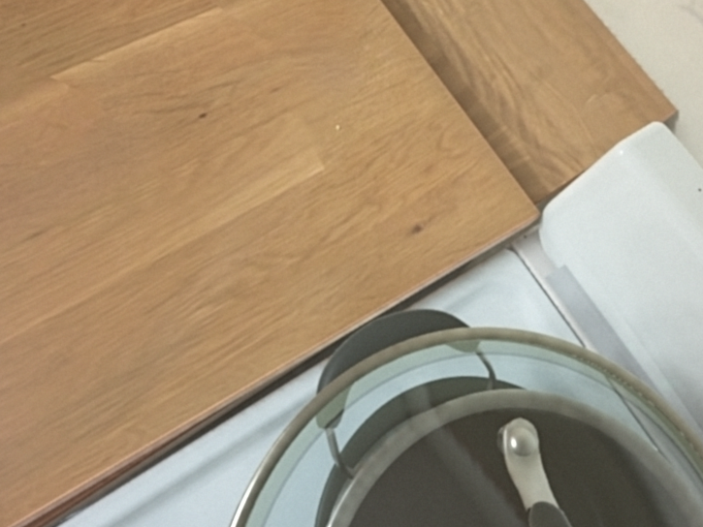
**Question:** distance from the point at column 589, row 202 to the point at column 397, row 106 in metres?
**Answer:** About 0.146 m

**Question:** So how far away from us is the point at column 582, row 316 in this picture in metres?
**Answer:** About 0.328 m

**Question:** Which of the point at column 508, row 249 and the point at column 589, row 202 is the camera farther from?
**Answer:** The point at column 508, row 249

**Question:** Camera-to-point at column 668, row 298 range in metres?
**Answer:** About 0.268 m

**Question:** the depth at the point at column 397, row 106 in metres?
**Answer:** About 0.340 m

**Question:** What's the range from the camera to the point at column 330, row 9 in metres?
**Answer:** About 0.359 m

